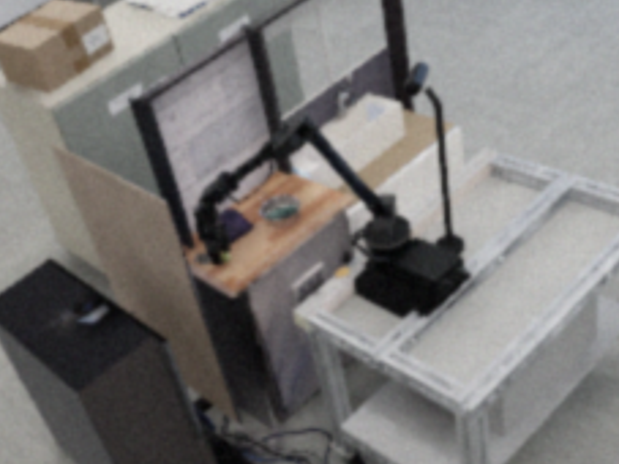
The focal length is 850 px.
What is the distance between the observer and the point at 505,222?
1.944 meters

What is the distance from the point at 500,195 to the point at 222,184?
0.666 metres

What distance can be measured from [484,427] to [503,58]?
7.111ft

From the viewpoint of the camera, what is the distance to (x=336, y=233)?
206.4cm

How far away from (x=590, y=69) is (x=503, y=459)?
1.895 metres

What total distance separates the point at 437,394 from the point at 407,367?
8.6cm

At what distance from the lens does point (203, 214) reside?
181.5 cm

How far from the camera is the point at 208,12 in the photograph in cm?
257.5

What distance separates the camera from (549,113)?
3.094 m

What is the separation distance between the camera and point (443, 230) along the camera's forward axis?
6.423 ft

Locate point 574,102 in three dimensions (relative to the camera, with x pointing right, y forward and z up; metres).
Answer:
(0.896, 3.119, 0.443)

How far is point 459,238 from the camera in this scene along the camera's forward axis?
6.260 ft

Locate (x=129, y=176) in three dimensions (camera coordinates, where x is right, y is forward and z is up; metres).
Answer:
(-0.544, 2.535, 0.171)

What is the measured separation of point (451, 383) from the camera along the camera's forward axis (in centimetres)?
156.2

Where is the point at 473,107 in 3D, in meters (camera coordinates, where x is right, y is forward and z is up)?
(0.578, 3.209, 0.445)

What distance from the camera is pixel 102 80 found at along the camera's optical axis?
7.734 feet

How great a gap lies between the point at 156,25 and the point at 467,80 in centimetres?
131.8

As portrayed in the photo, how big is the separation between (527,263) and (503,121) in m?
1.368
